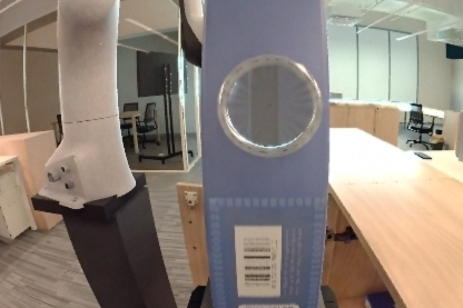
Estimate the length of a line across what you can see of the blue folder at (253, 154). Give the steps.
Real span ≈ 3.7 cm
Opposite edges: (201, 154), (329, 154)
Span in the image = 329 - 201 = 128 px
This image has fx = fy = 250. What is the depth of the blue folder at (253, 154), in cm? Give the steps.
Depth = focal length · real span / span in the image = 250 · 3.7 / 128 = 7.2 cm
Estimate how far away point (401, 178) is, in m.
0.649
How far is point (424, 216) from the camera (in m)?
0.434
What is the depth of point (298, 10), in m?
0.067
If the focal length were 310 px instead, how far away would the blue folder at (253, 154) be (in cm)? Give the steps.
Depth = focal length · real span / span in the image = 310 · 3.7 / 128 = 9.0 cm
